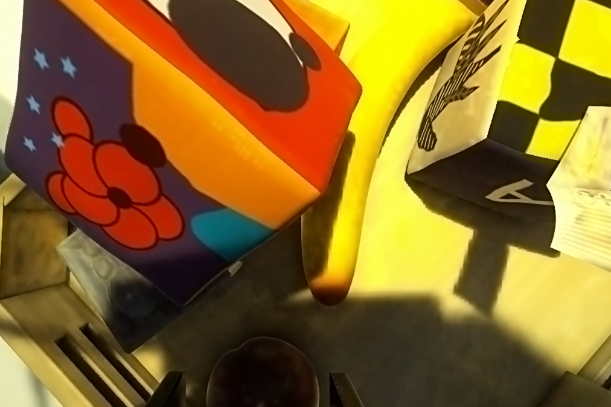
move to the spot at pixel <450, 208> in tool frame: 10.8 cm to the right; 8.0 cm up; 4.5 cm forward
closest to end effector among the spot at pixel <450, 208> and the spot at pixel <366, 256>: The spot at pixel <366, 256>
